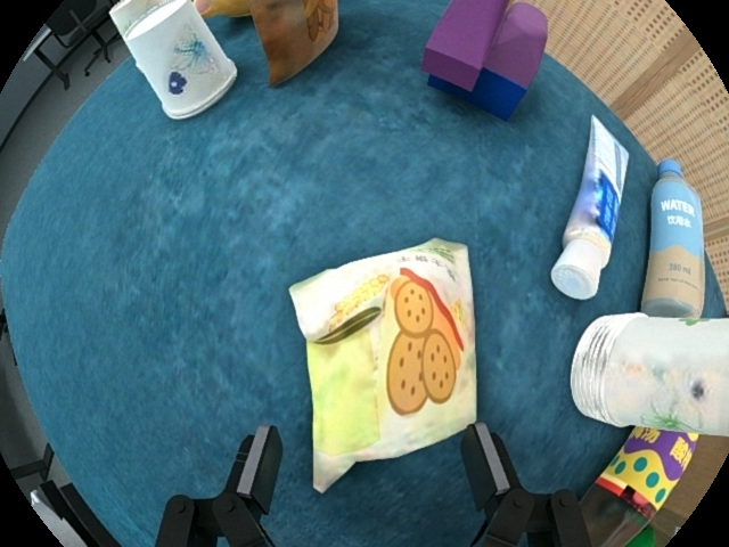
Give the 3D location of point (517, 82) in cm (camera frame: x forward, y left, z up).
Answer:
(13.7, -10.2, 12.8)

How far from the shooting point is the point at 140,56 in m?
0.11

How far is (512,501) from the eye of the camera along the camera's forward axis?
2.54 inches

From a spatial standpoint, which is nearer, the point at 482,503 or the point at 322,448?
the point at 482,503

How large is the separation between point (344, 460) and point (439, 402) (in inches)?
2.02

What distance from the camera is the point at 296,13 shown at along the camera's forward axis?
0.418 ft

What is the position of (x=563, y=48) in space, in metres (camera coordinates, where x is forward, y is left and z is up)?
(0.485, -0.590, 0.668)

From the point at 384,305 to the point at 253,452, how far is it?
82 millimetres

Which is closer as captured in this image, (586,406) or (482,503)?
(482,503)

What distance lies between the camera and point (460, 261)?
0.480ft

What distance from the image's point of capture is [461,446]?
0.11 m

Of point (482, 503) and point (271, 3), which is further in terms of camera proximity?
point (271, 3)

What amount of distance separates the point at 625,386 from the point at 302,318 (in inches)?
7.06

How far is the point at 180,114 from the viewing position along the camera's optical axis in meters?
0.17

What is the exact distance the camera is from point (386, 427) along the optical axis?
0.11 meters

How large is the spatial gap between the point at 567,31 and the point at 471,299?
3.025ft

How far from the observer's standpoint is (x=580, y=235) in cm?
13.4

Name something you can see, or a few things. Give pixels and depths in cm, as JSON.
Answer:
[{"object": "snack bag", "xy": [384, 351], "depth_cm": 11.1}, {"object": "blue-capped bottle", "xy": [678, 292], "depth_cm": 10.6}, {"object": "white paper cup", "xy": [202, 70], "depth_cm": 14.6}]
